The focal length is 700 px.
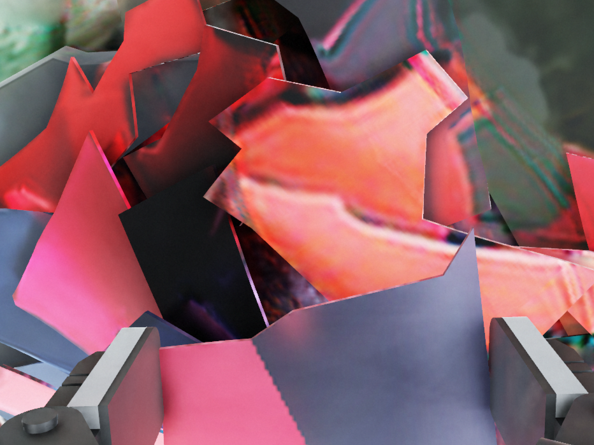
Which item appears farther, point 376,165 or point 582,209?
point 582,209

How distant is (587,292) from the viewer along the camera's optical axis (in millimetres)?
224

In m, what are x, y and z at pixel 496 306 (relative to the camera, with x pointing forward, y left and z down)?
(0.208, -0.059, 0.025)

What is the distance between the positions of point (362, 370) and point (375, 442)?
0.66 inches

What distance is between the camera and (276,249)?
0.182 metres

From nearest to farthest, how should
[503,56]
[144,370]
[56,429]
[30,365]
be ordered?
1. [56,429]
2. [144,370]
3. [503,56]
4. [30,365]

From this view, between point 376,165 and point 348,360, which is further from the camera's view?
point 376,165

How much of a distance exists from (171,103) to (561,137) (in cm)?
11.9

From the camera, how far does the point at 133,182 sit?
0.223m

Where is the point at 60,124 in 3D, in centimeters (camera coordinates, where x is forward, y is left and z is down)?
(20.3, 6.8, -2.8)

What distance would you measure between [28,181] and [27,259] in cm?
3.3

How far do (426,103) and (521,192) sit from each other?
55mm

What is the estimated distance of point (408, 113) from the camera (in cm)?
18.4

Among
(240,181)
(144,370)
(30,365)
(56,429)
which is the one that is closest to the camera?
(56,429)

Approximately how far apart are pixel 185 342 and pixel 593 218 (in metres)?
0.133

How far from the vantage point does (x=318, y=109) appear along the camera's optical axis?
0.568 ft

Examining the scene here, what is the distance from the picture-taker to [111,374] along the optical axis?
0.406 feet

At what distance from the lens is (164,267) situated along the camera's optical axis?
190 mm

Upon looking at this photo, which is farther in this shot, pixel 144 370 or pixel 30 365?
pixel 30 365

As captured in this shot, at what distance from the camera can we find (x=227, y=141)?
0.607ft

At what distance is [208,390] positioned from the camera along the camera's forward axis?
151mm

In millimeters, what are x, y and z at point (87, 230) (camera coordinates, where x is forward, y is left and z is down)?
(202, 60, 2)

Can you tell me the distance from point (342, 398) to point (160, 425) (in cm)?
3.9
